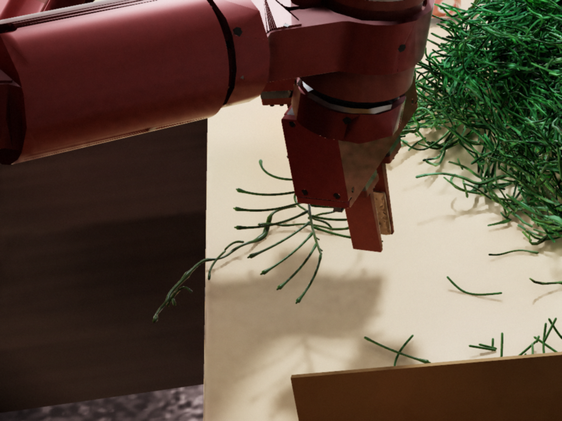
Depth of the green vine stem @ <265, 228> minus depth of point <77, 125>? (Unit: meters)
0.74

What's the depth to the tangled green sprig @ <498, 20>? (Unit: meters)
1.83

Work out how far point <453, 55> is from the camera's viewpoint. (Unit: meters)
1.83

